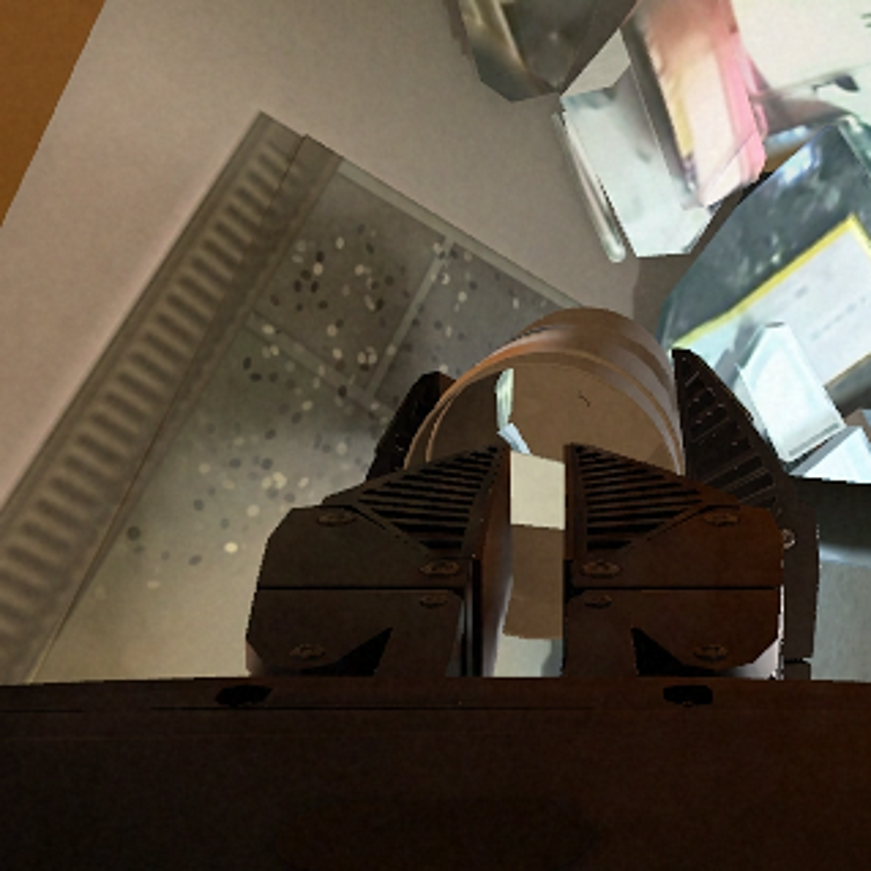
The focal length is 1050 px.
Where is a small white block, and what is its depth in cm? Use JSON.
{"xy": [632, 137], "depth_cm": 39.3}
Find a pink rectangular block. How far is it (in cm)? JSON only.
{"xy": [705, 110], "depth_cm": 40.4}
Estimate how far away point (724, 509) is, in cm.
15.2
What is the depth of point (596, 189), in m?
0.41
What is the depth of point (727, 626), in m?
0.11
